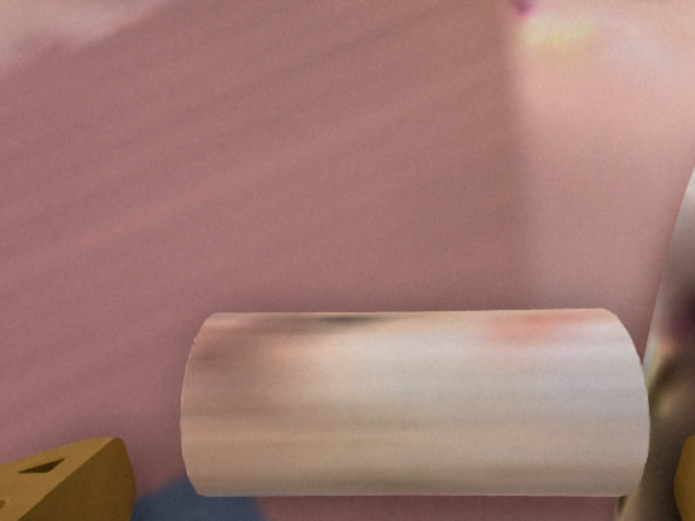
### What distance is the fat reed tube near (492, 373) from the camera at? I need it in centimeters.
7.7 cm

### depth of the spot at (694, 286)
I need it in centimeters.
10.8 cm

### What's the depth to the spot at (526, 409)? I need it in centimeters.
7.5 cm

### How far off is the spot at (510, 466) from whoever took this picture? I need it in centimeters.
7.7 cm

